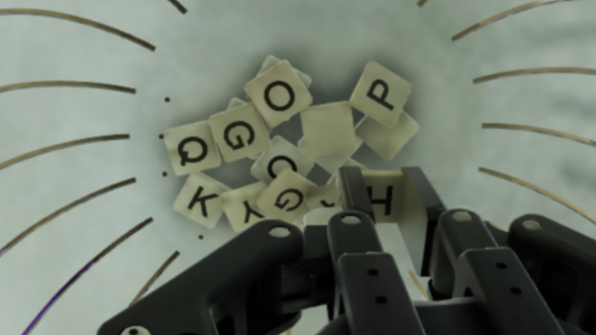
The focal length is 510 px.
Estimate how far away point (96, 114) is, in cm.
18.4
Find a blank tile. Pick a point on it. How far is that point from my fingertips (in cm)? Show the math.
Where the fingertips would meet: at (376, 192), depth: about 17.2 cm
Blank tile: at (319, 132), depth: about 18.7 cm
Forward = object depth - fingertip depth = 18.7 - 17.2 = 1.5 cm
Right of the fingertips: about -1.9 cm
Down from the fingertips: about -2.0 cm
Straight-line distance = sqrt(forward^2 + right^2 + down^2) = sqrt(1.5^2 + (-1.9)^2 + (-2.0)^2) = 3.1 cm
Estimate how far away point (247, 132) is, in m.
0.19
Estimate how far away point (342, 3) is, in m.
0.18
